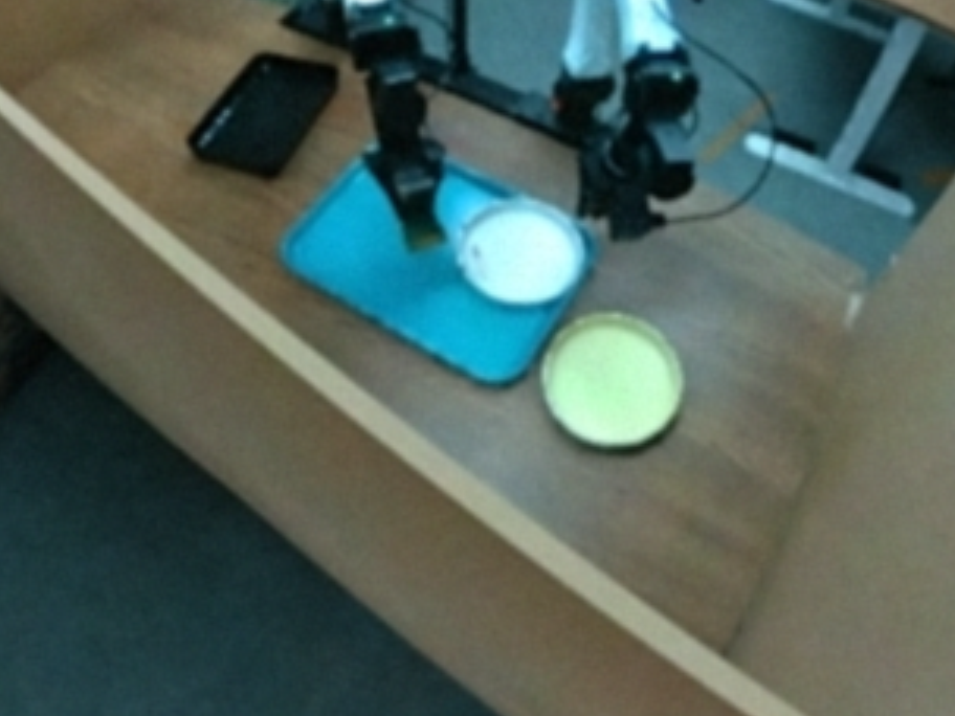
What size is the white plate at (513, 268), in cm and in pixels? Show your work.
True size ≈ 18.6 cm
Edge pixels: (459, 252), (584, 252)
Size in pixels = 584 − 459 = 125 px
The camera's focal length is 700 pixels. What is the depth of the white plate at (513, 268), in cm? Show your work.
Distance from the camera = focal length × true size / size in pixels = 700 × 18.6 / 125 = 104.2 cm
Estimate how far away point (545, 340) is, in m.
0.96
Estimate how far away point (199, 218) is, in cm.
110.8
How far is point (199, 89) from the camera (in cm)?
128.5
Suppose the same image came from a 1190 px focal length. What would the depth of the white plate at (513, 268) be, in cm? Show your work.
Distance from the camera = focal length × true size / size in pixels = 1190 × 18.6 / 125 = 177.1 cm
